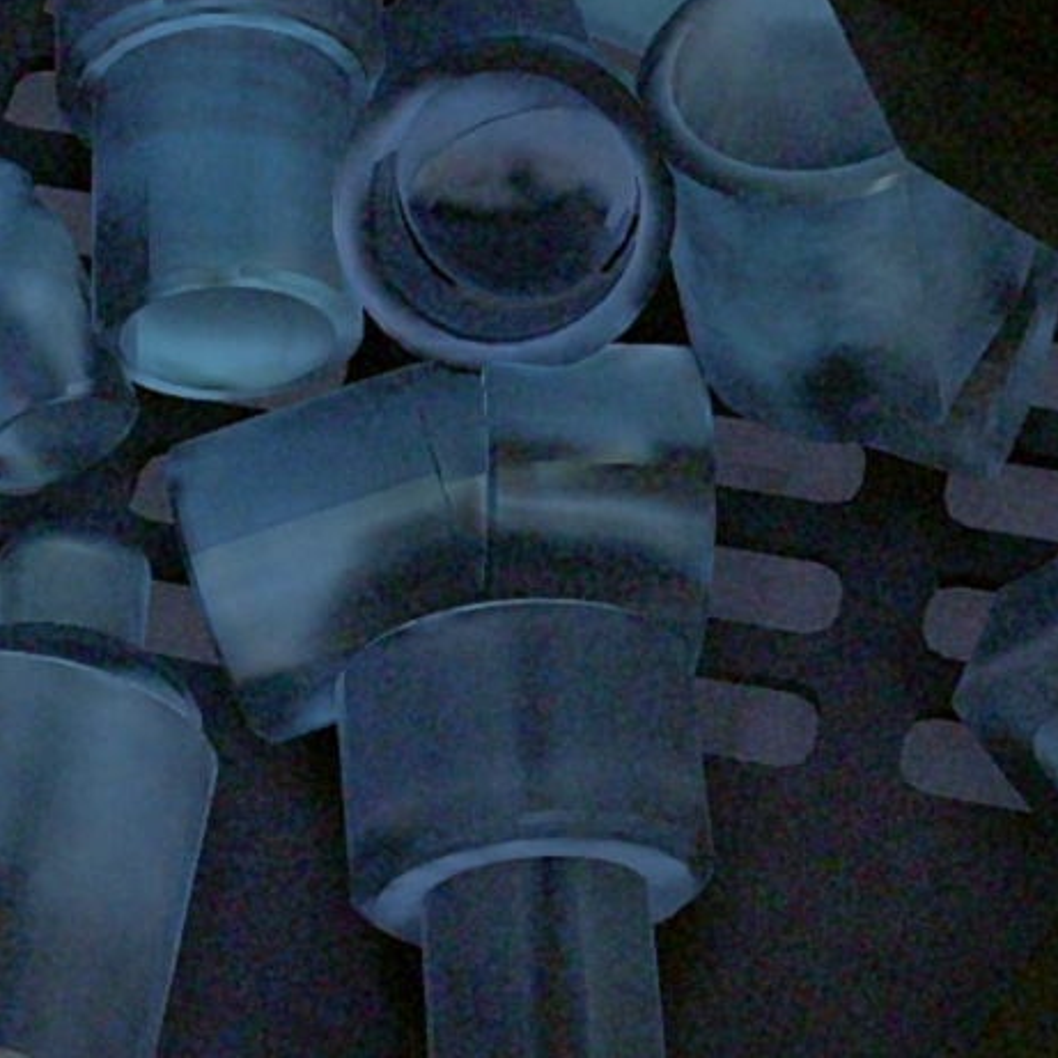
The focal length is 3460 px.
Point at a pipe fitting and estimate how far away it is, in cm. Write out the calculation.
Pixel: (469, 95)
Opposite edges: (339, 252), (642, 101)
Apparent size = √((642 - 339)² + (252 - 101)²) = 339 px
Actual size ≈ 3.3 cm
Distance from the camera = focal length · actual size / apparent size = 3460 · 3.3 / 339 = 33.7 cm
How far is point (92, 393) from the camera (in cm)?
36.4
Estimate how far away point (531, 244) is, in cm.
36.9
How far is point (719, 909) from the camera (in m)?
0.345
